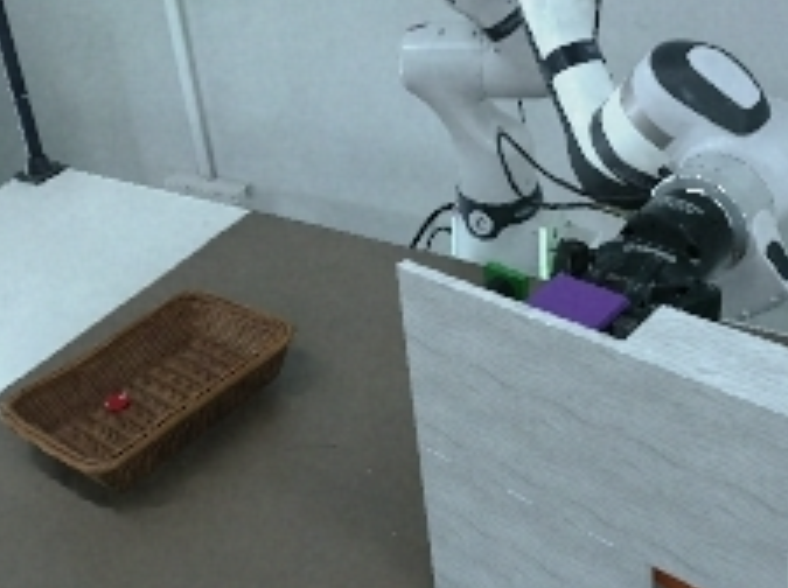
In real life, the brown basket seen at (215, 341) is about 0.293 meters long.
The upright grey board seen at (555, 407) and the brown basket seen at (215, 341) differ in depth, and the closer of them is the upright grey board.
